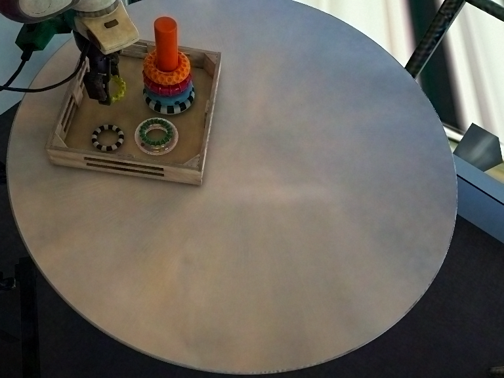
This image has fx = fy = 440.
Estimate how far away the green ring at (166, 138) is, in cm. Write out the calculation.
Actual span ≈ 6.0 cm
Edge pixels: (140, 134), (171, 130)
Span in the image = √((171 - 140)² + (134 - 130)²) = 31 px
Depth = focal length · actual span / span in the image = 440 · 6.0 / 31 = 85.2 cm
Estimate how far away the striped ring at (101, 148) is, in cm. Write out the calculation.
Actual span ≈ 6.1 cm
Edge pixels: (91, 137), (124, 137)
Span in the image = 124 - 91 = 33 px
Depth = focal length · actual span / span in the image = 440 · 6.1 / 33 = 81.3 cm
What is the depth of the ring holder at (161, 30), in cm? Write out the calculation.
Actual span ≈ 3.9 cm
Edge pixels: (155, 44), (177, 44)
Span in the image = 177 - 155 = 22 px
Depth = focal length · actual span / span in the image = 440 · 3.9 / 22 = 78.0 cm
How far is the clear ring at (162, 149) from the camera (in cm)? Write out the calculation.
Actual span ≈ 8.3 cm
Edge pixels: (134, 136), (178, 136)
Span in the image = 178 - 134 = 44 px
Depth = focal length · actual span / span in the image = 440 · 8.3 / 44 = 83.0 cm
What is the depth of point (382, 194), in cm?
89.1
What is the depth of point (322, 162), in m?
0.909
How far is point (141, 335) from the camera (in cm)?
70.3
